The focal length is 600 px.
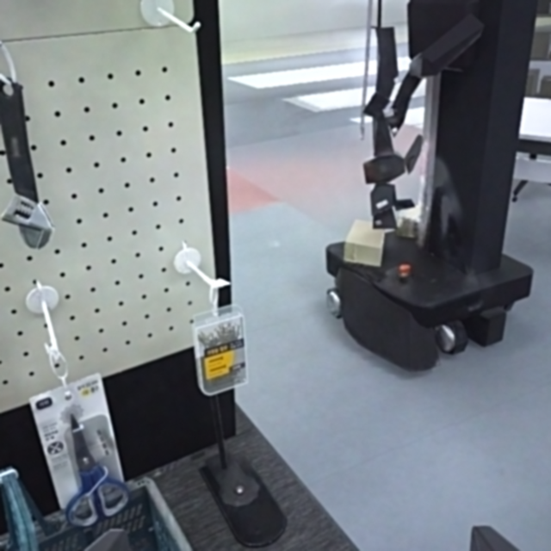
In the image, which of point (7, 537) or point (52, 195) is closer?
point (52, 195)

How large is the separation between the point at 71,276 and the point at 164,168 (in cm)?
16.1

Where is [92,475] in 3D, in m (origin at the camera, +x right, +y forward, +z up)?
(-0.209, 0.680, -0.229)

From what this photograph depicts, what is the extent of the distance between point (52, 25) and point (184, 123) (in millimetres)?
164

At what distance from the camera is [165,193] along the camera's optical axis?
2.246 ft

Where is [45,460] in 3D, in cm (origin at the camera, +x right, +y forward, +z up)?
(-32.5, 83.9, -26.1)

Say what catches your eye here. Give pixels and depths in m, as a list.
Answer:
- scissors [98, 470]: 0.680 m
- adjustable wrench [13, 111]: 0.491 m

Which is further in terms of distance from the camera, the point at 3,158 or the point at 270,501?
the point at 270,501

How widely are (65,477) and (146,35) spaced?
0.487m

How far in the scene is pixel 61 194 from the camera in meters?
0.624

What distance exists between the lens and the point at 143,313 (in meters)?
0.739

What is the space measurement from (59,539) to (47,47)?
0.551 m

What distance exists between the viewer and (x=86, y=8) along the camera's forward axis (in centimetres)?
56.3

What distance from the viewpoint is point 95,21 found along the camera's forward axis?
57.2cm

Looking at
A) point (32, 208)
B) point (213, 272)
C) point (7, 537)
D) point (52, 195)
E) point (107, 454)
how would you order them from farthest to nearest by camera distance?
point (7, 537) → point (213, 272) → point (107, 454) → point (52, 195) → point (32, 208)

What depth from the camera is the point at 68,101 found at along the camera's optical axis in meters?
0.589

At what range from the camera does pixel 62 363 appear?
71.0 centimetres

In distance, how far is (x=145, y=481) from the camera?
75.0 centimetres
